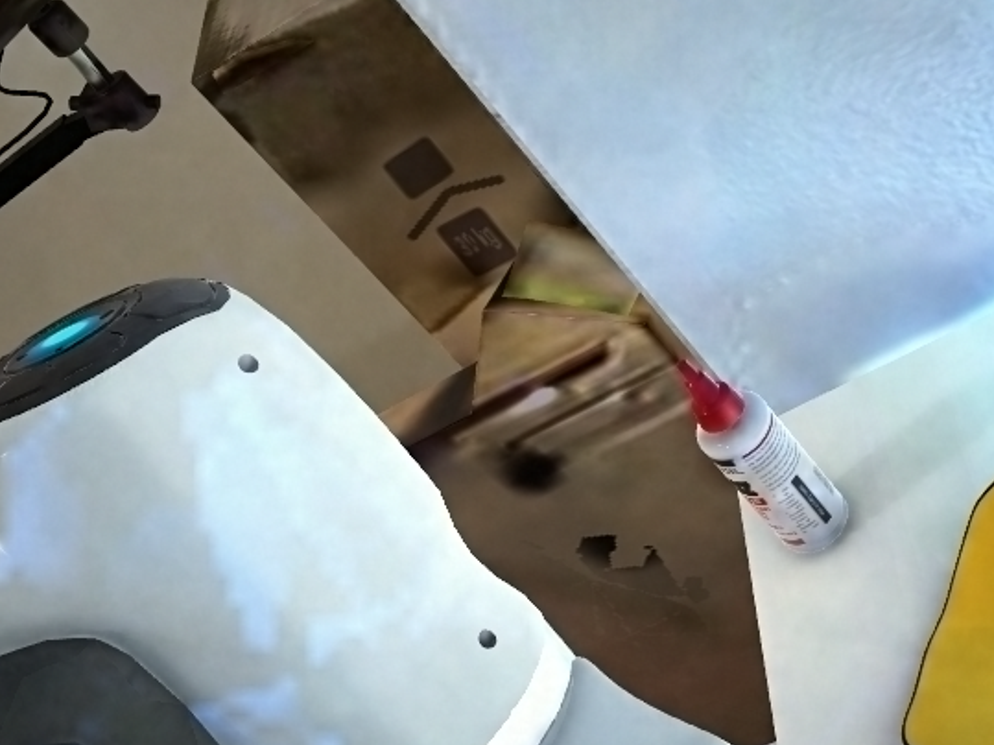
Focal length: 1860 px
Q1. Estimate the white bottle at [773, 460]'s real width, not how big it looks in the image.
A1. ~1.6 inches

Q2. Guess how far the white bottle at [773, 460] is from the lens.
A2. ~38.4 inches

